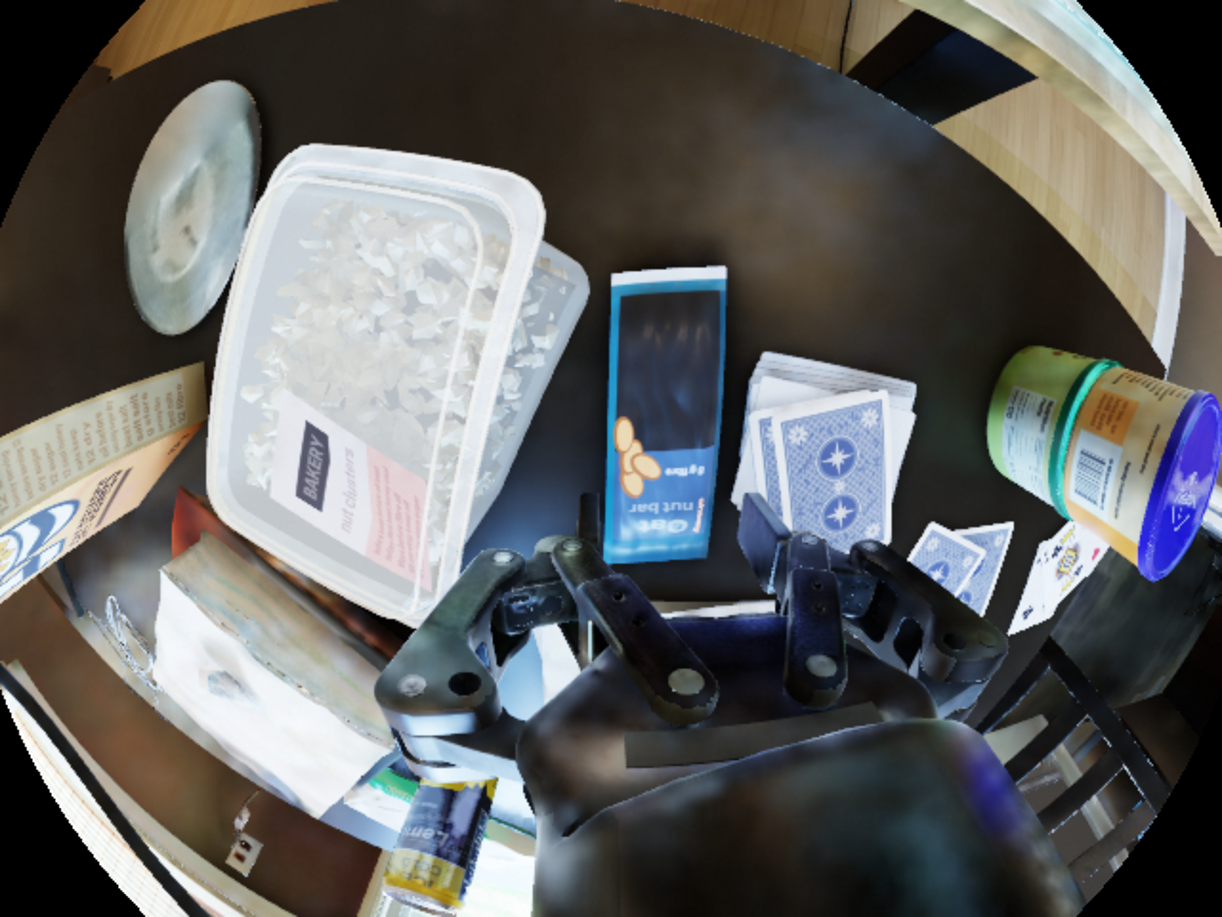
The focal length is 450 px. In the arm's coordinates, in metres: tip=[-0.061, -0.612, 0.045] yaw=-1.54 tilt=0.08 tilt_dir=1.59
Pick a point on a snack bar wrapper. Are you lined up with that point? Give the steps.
Snack bar wrapper: at (652, 476)
Going straight down, the gripper lands at: (665, 483)
Gap right in the image ≈ -0.006 m
Gap up in the image ≈ 0.003 m
Image right, in the arm's axes = (cos(yaw), sin(yaw)) = (cos(-1.54), sin(-1.54)) = (0.031, -1.000)
Image up, in the arm's axes = (-sin(yaw), cos(yaw)) = (1.000, 0.031)
Move = gap right × image right + gap up × image up = -0.006 × (0.031, -1.000) + 0.003 × (1.000, 0.031) = (0.003, 0.006) m
Goal = tip + move = (-0.061, -0.612) + (0.003, 0.006) = (-0.058, -0.606) m
Distance to move = √(0.003² + 0.006²) = 0.007 m
Lined up (within 0.02 m)? 0.007 < 0.02, so yes
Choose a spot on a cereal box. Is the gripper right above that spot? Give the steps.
Cereal box: at (157, 423)
Going straight down, the gripper lands at: (665, 483)
Gap right in the image ≈ -0.298 m
Gap up in the image ≈ 0.033 m
Image right, in the arm's axes = (cos(yaw), sin(yaw)) = (cos(-1.54), sin(-1.54)) = (0.031, -1.000)
Image up, in the arm's axes = (-sin(yaw), cos(yaw)) = (1.000, 0.031)
Move = gap right × image right + gap up × image up = -0.298 × (0.031, -1.000) + 0.033 × (1.000, 0.031) = (0.024, 0.299) m
Goal = tip + move = (-0.061, -0.612) + (0.024, 0.299) = (-0.037, -0.313) m
Distance to move = √(0.024² + 0.299²) = 0.300 m
Lined up (within 0.02 m)? 0.300 ≥ 0.02, so no
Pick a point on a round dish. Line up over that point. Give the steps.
Round dish: at (189, 274)
Going straight down, the gripper lands at: (665, 483)
Gap right in the image ≈ -0.302 m
Gap up in the image ≈ 0.123 m
Image right, in the arm's axes = (cos(yaw), sin(yaw)) = (cos(-1.54), sin(-1.54)) = (0.031, -1.000)
Image up, in the arm's axes = (-sin(yaw), cos(yaw)) = (1.000, 0.031)
Move = gap right × image right + gap up × image up = -0.302 × (0.031, -1.000) + 0.123 × (1.000, 0.031) = (0.114, 0.306) m
Goal = tip + move = (-0.061, -0.612) + (0.114, 0.306) = (0.053, -0.306) m
Distance to move = √(0.114² + 0.306²) = 0.327 m
Lined up before the move (within 0.02 m)? 0.327 ≥ 0.02, so no
